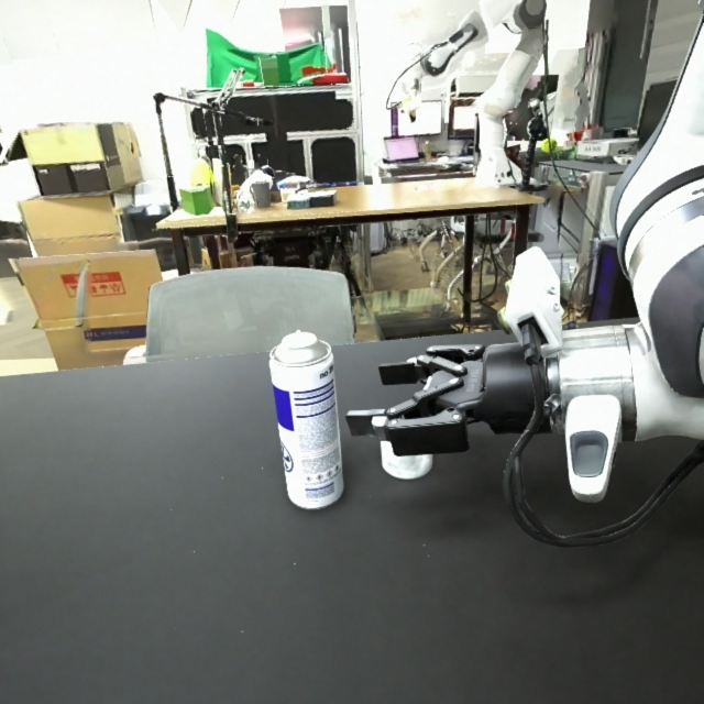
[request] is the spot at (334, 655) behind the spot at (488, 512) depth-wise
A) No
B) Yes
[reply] A)
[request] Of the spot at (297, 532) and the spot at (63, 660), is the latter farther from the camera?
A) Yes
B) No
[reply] B)
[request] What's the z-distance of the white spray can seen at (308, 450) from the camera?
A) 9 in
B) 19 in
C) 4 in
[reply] B)
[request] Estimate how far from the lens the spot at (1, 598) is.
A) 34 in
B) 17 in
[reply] B)
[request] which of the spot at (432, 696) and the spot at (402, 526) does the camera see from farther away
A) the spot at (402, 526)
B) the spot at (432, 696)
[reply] A)
